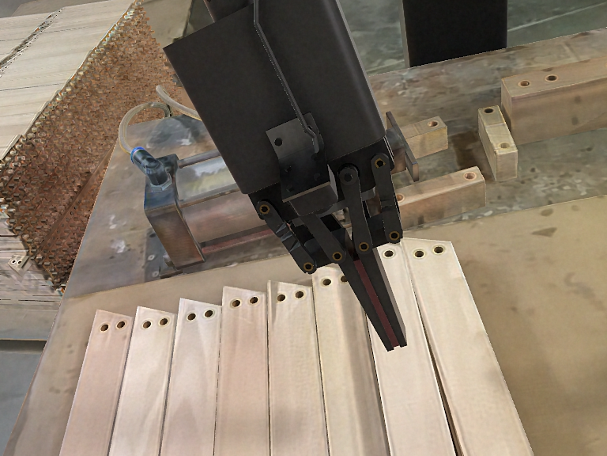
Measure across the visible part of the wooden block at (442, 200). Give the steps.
Real span ≈ 4.2 cm
Edge pixels: (436, 178), (447, 216)
Span in pixels = √((447 - 436)² + (216 - 178)²) = 40 px
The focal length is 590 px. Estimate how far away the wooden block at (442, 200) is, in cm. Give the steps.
Distance from the camera = focal length × real span / span in pixels = 590 × 4.2 / 40 = 62.0 cm
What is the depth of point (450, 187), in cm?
60.0
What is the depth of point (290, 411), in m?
0.47
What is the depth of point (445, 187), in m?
0.60
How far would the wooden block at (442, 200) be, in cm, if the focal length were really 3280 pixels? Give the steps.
Distance from the camera = focal length × real span / span in pixels = 3280 × 4.2 / 40 = 344.4 cm
